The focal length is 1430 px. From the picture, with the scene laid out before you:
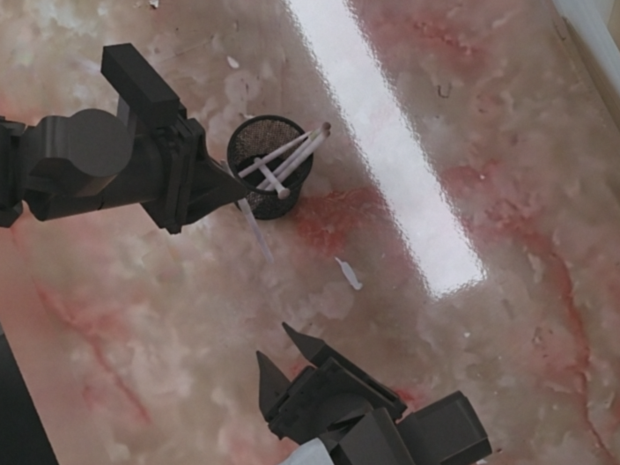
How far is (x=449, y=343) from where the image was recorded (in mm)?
1509

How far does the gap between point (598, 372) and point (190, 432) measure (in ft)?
1.422

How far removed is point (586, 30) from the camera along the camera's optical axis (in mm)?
1578

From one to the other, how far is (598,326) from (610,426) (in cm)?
10.9

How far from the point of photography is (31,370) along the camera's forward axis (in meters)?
1.459

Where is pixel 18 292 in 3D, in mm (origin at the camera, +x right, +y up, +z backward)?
(-302, -62, -1484)

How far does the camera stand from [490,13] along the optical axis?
64.71 inches

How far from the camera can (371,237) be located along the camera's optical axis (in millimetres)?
1540

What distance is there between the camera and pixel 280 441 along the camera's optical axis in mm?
1458

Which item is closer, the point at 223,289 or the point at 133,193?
the point at 133,193

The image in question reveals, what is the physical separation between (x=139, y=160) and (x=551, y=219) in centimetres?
55.4

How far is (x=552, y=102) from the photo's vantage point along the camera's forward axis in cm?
161.3

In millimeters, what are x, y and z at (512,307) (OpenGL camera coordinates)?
(217, -80, -1528)

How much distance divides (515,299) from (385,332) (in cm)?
14.7

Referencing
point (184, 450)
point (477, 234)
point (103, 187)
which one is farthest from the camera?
point (477, 234)

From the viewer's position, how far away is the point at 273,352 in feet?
4.882

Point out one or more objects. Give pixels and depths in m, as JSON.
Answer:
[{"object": "white brush", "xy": [253, 223], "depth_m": 1.331}]

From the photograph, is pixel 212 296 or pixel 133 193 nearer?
pixel 133 193
